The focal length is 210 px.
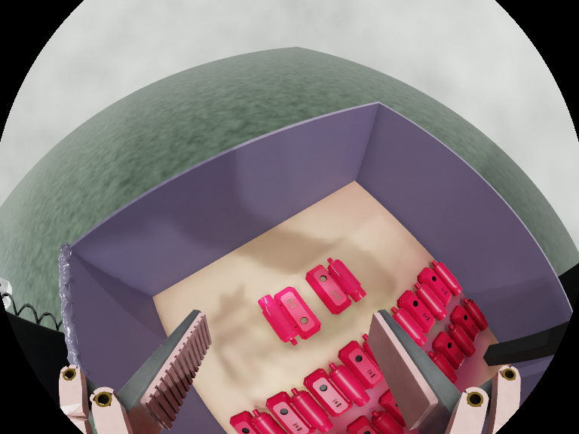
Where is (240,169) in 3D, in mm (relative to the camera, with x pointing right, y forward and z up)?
(-63, 254, 60)

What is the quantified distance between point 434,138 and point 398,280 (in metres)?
0.27

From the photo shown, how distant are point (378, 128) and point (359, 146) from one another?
0.06 m

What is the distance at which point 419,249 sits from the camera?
38.1 cm

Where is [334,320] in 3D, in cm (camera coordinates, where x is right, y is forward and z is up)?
(7.5, 31.0, -17.4)

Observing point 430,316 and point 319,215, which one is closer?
point 430,316

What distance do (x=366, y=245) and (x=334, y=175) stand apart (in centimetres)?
15.6

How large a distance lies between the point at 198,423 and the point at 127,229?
0.28 metres

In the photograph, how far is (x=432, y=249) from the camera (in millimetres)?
368

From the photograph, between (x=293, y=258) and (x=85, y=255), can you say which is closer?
(x=85, y=255)

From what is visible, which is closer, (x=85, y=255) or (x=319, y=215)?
(x=85, y=255)

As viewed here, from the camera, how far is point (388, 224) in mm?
417

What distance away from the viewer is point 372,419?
19.4cm

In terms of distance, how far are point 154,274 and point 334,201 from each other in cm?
38.9

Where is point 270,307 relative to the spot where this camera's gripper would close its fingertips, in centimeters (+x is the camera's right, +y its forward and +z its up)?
(-3.0, 19.8, -8.8)

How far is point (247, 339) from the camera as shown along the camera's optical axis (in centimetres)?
29.1

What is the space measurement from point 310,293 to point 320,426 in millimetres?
231

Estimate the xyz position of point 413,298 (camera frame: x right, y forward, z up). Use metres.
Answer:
(0.223, 0.304, -0.147)

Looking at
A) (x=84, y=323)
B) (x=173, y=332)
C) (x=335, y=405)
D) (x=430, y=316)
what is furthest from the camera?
(x=430, y=316)

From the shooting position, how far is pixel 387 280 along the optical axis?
0.35 m

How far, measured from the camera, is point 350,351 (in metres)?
0.26

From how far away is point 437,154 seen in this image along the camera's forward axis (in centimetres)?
27.1

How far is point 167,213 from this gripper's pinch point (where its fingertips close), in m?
0.20

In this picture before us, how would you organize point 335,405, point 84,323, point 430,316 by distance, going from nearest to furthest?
point 84,323
point 335,405
point 430,316

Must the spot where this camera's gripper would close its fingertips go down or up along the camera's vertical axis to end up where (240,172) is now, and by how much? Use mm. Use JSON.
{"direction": "up", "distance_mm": 112}

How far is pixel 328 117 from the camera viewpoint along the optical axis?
276 millimetres

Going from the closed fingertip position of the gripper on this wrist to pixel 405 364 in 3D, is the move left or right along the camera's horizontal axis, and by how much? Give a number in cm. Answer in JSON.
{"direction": "right", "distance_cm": 4.0}
